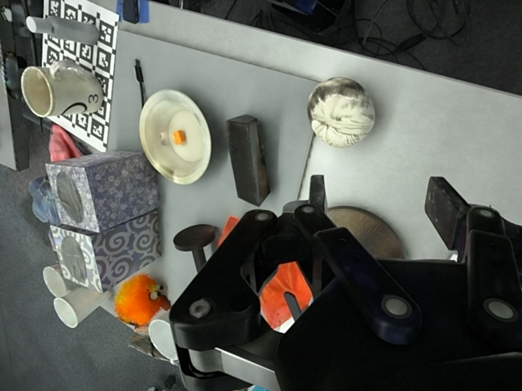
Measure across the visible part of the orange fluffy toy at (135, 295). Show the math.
True size ≈ 9.8 cm
Edge pixels: (126, 281), (151, 320)
Size in pixels = √((151 − 126)² + (320 − 281)²) = 46 px
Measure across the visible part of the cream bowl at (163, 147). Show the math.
True size ≈ 15.7 cm
Edge pixels: (154, 94), (197, 180)
Size in pixels = √((197 − 154)² + (180 − 94)²) = 96 px
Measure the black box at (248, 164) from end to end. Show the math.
True size ≈ 13.8 cm
Edge pixels: (239, 115), (256, 206)
Size in pixels = √((256 − 239)² + (206 − 115)²) = 93 px
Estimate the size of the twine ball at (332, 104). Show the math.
True size ≈ 8.6 cm
Edge pixels: (315, 87), (364, 136)
Size in pixels = √((364 − 315)² + (136 − 87)²) = 69 px
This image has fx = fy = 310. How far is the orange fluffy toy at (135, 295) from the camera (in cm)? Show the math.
Distance = focal length × true size / size in pixels = 310 × 9.8 / 46 = 66.0 cm
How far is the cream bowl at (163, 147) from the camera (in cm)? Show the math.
Distance = focal length × true size / size in pixels = 310 × 15.7 / 96 = 50.7 cm
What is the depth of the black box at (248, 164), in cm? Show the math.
Distance = focal length × true size / size in pixels = 310 × 13.8 / 93 = 46.0 cm
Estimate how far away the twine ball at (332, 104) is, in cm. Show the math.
Distance = focal length × true size / size in pixels = 310 × 8.6 / 69 = 38.6 cm
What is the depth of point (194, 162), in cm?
54.5
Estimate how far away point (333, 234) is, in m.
0.103
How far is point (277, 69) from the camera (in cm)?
45.1
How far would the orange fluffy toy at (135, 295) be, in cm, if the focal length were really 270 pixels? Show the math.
Distance = focal length × true size / size in pixels = 270 × 9.8 / 46 = 57.5 cm
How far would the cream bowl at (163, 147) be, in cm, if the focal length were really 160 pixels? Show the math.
Distance = focal length × true size / size in pixels = 160 × 15.7 / 96 = 26.2 cm
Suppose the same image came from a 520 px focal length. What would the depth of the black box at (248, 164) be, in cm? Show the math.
Distance = focal length × true size / size in pixels = 520 × 13.8 / 93 = 77.2 cm
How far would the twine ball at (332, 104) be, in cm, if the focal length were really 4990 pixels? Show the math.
Distance = focal length × true size / size in pixels = 4990 × 8.6 / 69 = 621.9 cm
